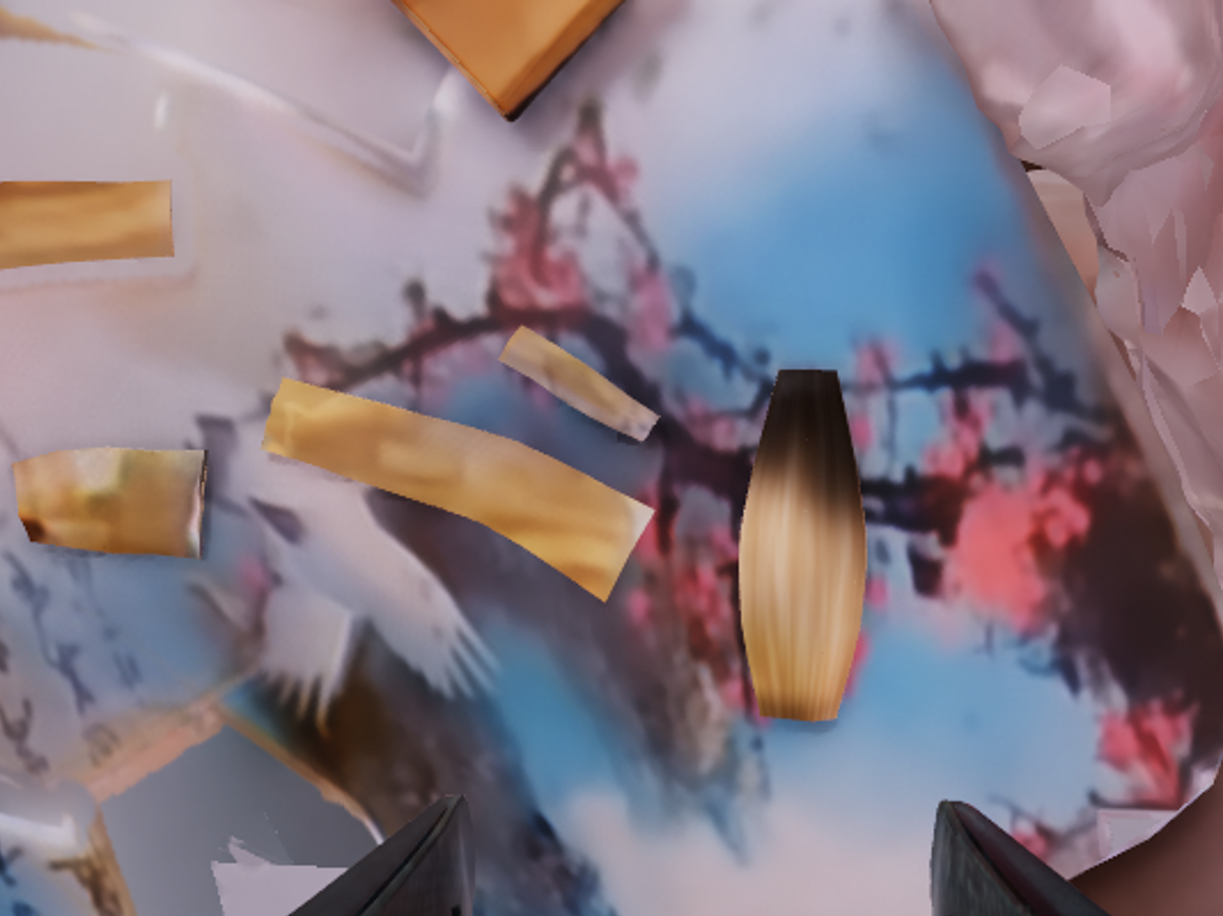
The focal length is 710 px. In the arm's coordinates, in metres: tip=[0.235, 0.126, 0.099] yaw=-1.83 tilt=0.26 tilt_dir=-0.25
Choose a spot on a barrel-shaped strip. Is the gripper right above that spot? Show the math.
Barrel-shaped strip: pixel (797, 515)
Going straight down, the gripper lands at: (695, 624)
Error right in the picture ≈ 0.027 m
Error up in the picture ≈ 0.029 m
Picture right, in the arm's axes = (cos(yaw), sin(yaw)) = (cos(-1.83), sin(-1.83)) = (-0.256, -0.967)
Picture up, in the arm's axes = (-sin(yaw), cos(yaw)) = (0.967, -0.256)
Move = error right × picture right + error up × picture up = 0.027 × (-0.256, -0.967) + 0.029 × (0.967, -0.256) = (0.021, -0.034) m
Goal = tip + move = (0.235, 0.126) + (0.021, -0.034) = (0.256, 0.092) m
Length of the move = √(0.021² + (-0.034)²) = 0.040 m
Lined up (within 0.02 m)? 0.040 ≥ 0.02, so no
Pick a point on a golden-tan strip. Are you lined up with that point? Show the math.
Golden-tan strip: pixel (606, 522)
Going straight down, the gripper lands at: (695, 624)
Error right in the picture ≈ -0.023 m
Error up in the picture ≈ 0.027 m
Picture right, in the arm's axes = (cos(yaw), sin(yaw)) = (cos(-1.83), sin(-1.83)) = (-0.256, -0.967)
Picture up, in the arm's axes = (-sin(yaw), cos(yaw)) = (0.967, -0.256)
Move = error right × picture right + error up × picture up = -0.023 × (-0.256, -0.967) + 0.027 × (0.967, -0.256) = (0.032, 0.015) m
Goal = tip + move = (0.235, 0.126) + (0.032, 0.015) = (0.267, 0.141) m
Length of the move = √(0.032² + 0.015²) = 0.035 m
Lined up (within 0.02 m)? 0.035 ≥ 0.02, so no
